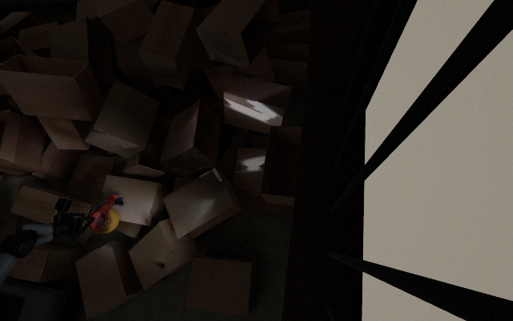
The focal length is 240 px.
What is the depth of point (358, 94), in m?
0.721
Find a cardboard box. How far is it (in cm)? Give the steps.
Location: (56, 85)
Endpoints: (48, 117), (54, 58)
Size in pixels = sqrt((54 - 48)^2 + (117 - 58)^2) = 59 px
Physical size: about 22.8 cm
Distance from the camera = focal length * physical size / size in pixels = 240 * 22.8 / 59 = 92.7 cm
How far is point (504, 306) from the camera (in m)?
0.072
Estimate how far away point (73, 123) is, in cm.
100.4
